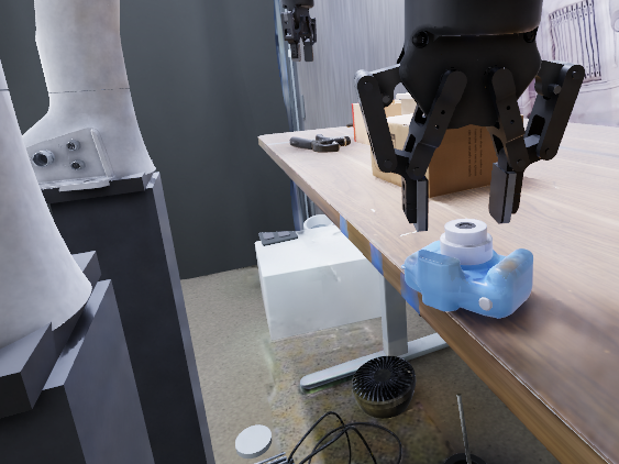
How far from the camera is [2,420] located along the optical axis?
0.262m

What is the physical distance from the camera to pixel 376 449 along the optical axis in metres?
1.259

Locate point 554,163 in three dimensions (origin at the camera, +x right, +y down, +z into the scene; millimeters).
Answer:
(383, -108, 602)

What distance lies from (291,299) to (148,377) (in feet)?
3.221

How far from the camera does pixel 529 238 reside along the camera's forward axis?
1.174ft

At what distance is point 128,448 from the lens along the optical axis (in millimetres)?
374

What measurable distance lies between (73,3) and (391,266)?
23.12 inches

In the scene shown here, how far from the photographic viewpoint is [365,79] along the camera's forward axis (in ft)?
0.738

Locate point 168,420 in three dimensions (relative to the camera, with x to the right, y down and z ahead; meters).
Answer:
(-0.241, 0.333, 0.865)

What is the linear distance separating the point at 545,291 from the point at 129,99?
2.256ft

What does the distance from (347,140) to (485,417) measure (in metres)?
0.954

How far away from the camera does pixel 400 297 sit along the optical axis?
4.888 ft

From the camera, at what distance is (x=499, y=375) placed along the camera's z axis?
0.224m

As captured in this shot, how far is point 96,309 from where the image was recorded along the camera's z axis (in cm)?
34.3

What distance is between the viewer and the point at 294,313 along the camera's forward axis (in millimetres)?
1808

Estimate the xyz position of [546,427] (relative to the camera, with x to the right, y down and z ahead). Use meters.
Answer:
(0.111, 0.089, 0.193)
